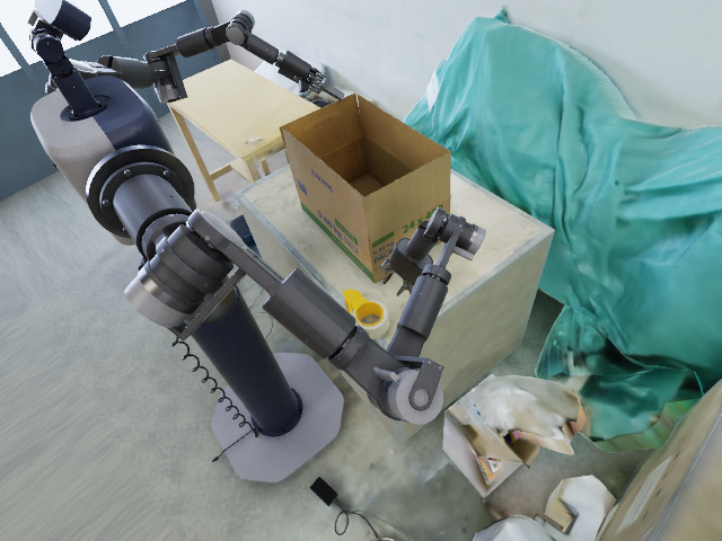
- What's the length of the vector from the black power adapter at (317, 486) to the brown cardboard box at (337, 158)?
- ~118 cm
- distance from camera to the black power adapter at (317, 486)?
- ~160 cm
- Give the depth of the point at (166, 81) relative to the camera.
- ~139 cm
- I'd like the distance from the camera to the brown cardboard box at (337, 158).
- ~150 cm
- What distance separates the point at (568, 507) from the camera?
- ~133 cm
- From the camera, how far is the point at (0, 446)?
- ~189 cm
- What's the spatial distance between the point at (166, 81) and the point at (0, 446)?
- ~172 cm
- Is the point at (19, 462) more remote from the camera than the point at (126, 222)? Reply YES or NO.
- YES
